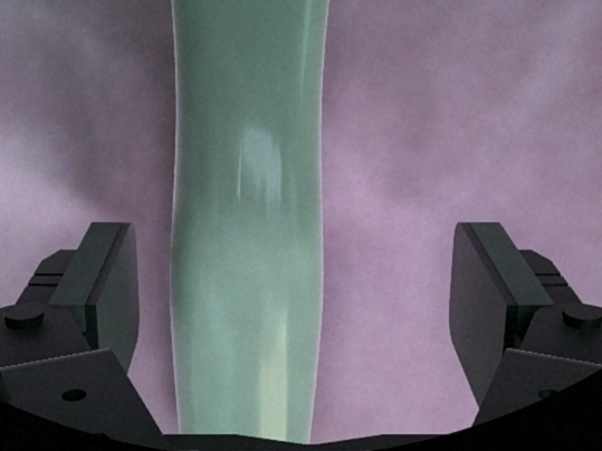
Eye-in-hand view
For the point at (29, 332) versus the point at (302, 220), the deeper object is the point at (302, 220).
Of the point at (485, 402) and the point at (237, 272), the camera is farther from the point at (237, 272).
The z-distance from the camera to the point at (494, 342) is 143 mm.
The camera is separated from the point at (215, 324) by 164 mm.
